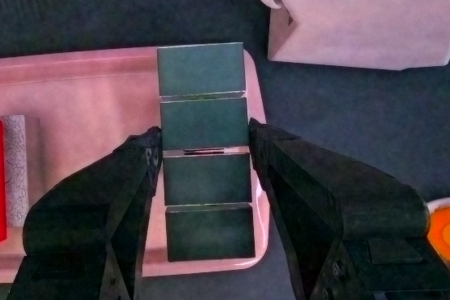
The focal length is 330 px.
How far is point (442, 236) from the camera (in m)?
0.207
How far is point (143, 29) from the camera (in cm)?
23.4
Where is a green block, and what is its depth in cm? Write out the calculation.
Location: (227, 119)
Endpoints: (161, 127), (248, 122)
Size in the image = √((248 − 161)² + (127 − 122)²) = 87 px
True size ≈ 3.7 cm
Depth = focal length × true size ÷ size in the image = 330 × 3.7 ÷ 87 = 14.0 cm
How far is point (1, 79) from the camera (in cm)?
23.1
